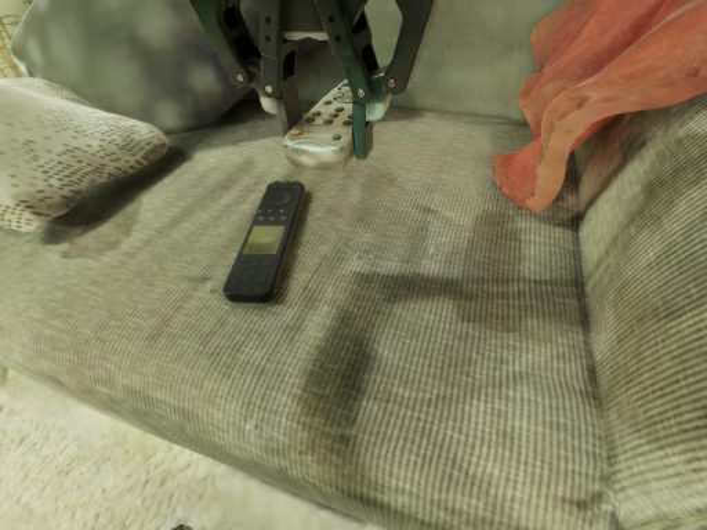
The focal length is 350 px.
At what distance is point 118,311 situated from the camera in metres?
0.371

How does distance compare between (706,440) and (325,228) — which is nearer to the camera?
(706,440)

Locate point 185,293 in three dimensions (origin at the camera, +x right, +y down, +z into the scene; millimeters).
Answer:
(-181, 31, 381)

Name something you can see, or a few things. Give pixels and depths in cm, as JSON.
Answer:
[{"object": "light grey remote control", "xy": [332, 131], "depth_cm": 23.2}, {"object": "long black remote control", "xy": [274, 214], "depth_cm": 43.7}]

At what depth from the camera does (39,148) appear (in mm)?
422

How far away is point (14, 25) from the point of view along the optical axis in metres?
0.739

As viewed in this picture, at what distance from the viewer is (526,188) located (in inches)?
15.99

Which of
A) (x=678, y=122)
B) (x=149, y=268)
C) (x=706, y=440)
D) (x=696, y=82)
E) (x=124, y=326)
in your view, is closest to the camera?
(x=706, y=440)

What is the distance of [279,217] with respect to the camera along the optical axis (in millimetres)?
432

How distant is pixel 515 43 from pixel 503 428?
0.532m

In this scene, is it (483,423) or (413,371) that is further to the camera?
(413,371)

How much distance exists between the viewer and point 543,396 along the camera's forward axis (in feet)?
0.922

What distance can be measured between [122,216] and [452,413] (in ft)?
1.584

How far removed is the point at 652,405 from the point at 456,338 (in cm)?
14.0

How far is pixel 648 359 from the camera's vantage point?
0.767ft

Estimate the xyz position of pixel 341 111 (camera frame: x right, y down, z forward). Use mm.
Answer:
(-8, -111, 254)

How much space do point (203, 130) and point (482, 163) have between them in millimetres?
494

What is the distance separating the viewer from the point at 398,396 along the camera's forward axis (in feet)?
0.953
